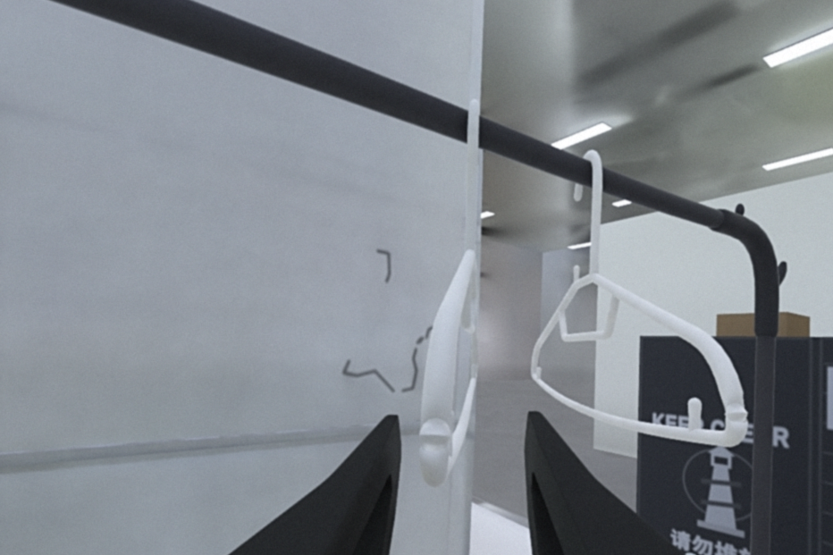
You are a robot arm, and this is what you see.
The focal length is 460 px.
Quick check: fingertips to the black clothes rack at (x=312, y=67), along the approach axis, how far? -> Along the tool axis, the black clothes rack at (x=312, y=67) sits beyond the tool tip by 175 mm.
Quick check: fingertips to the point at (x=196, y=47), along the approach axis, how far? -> Along the tool axis, the point at (x=196, y=47) sits beyond the tool tip by 154 mm.
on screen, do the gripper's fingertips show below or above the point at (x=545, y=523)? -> In the picture, the gripper's fingertips are above the point at (x=545, y=523).
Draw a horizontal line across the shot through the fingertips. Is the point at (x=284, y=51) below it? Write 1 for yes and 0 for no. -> 0.
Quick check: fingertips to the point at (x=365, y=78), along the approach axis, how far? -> Along the tool axis, the point at (x=365, y=78) sits beyond the tool tip by 190 mm.
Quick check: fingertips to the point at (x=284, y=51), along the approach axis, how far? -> Along the tool axis, the point at (x=284, y=51) sits beyond the tool tip by 169 mm.
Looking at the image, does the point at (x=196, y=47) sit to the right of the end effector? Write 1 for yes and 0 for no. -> 0
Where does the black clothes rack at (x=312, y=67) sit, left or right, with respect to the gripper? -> Relative to the end effector, the black clothes rack at (x=312, y=67) falls on the left.
